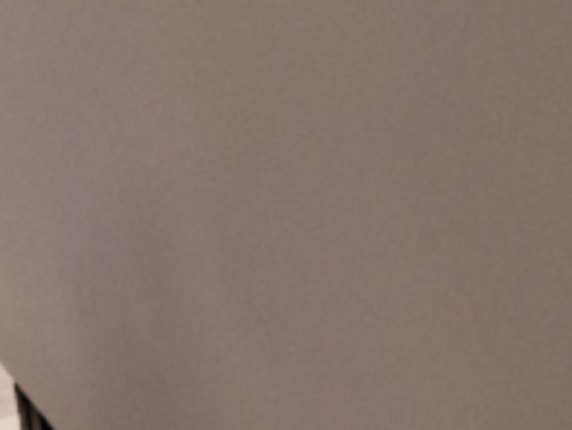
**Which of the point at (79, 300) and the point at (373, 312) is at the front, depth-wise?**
The point at (373, 312)

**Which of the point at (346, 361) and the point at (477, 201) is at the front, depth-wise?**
The point at (477, 201)

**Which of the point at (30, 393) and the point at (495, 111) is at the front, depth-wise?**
The point at (495, 111)

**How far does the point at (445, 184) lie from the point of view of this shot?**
397 mm

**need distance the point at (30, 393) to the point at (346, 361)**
405 mm

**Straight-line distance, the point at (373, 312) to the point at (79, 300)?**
285 mm

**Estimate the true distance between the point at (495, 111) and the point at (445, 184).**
36 mm

